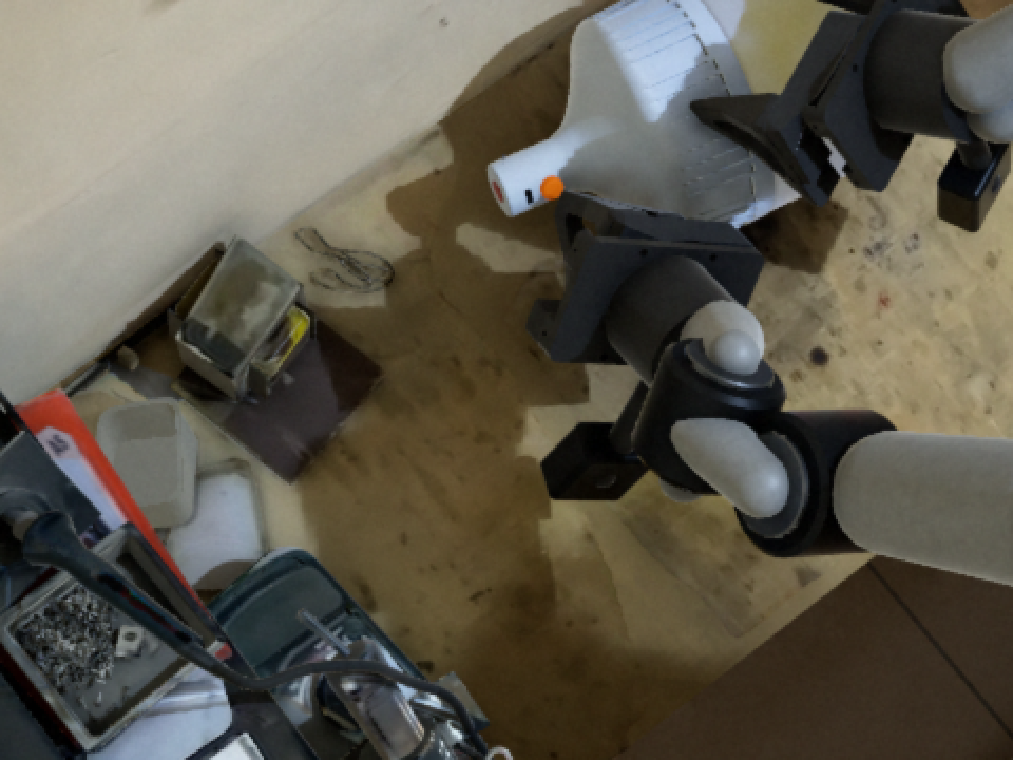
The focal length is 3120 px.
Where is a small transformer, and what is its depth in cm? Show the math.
Position in the image: (243, 330)
Edge pixels: (202, 376), (283, 270)
Size in the image = sqrt((283 - 202)^2 + (376 - 270)^2) = 133 px
Real size ≈ 6.8 cm
Distance from the camera = focal length * real size / size in the image = 3120 * 6.8 / 133 = 159.5 cm
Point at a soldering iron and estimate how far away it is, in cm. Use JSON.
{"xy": [108, 583], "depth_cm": 131.1}
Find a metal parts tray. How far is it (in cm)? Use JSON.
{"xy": [153, 666], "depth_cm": 138.1}
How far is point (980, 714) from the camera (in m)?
2.334
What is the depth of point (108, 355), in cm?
156.9
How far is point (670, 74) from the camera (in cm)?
152.0
